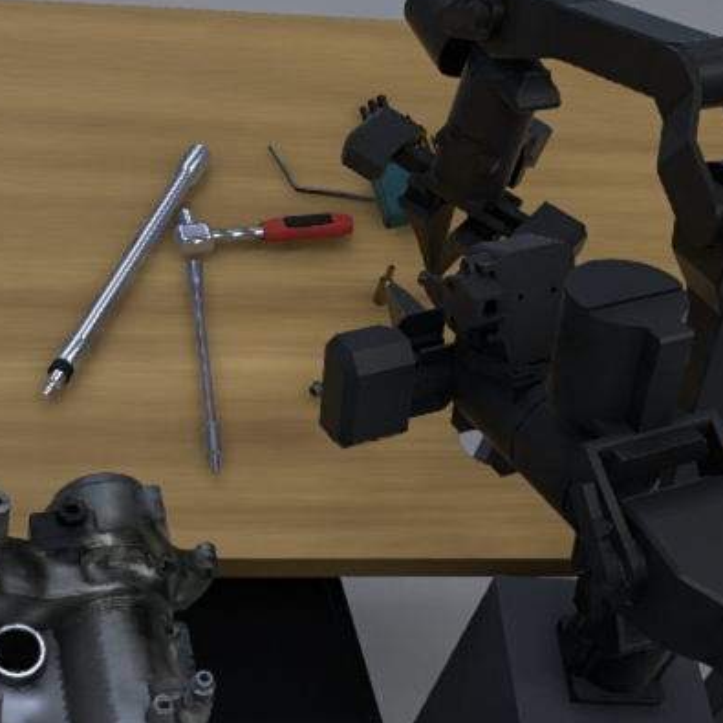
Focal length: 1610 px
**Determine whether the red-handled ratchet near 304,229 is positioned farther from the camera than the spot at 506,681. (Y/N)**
Y

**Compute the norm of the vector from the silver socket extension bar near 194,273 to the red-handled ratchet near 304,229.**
11cm

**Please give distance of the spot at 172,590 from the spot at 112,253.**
45cm

